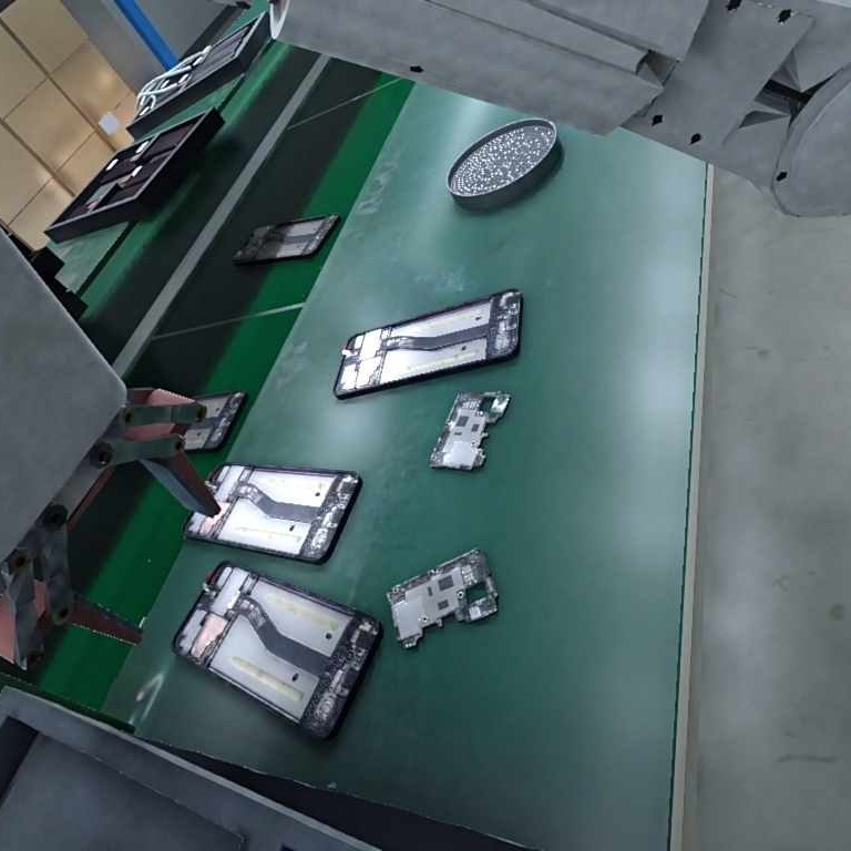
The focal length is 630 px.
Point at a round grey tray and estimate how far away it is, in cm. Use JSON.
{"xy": [499, 162], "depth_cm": 63.3}
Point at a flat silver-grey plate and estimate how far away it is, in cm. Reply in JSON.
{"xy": [449, 584], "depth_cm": 38.0}
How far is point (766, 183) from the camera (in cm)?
20.6
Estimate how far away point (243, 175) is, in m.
1.08
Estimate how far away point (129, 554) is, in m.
0.59
